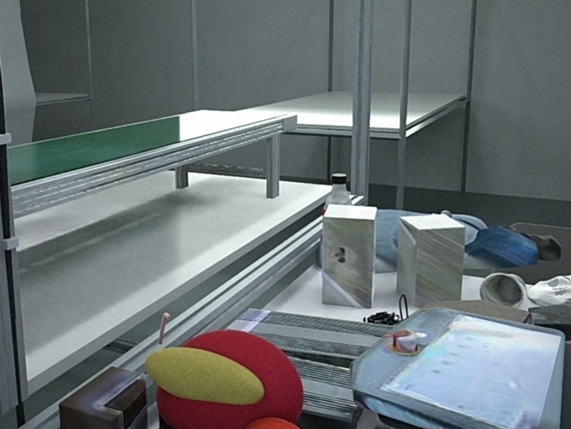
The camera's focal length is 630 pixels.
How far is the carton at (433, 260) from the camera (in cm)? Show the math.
Real size ≈ 12.3 cm
Opposite edges: (397, 259), (463, 262)
Size in the image = √((463 - 397)² + (262 - 259)²) = 66 px
Depth = focal length · real size / size in the image = 630 · 12.3 / 66 = 117.4 cm
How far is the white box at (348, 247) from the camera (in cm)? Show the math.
Real size ≈ 18.8 cm
Opposite edges: (347, 306), (350, 205)
Size in the image = √((350 - 347)² + (306 - 205)²) = 101 px
Depth = focal length · real size / size in the image = 630 · 18.8 / 101 = 117.3 cm
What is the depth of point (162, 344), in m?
0.881
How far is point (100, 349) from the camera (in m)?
2.486
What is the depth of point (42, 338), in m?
0.855
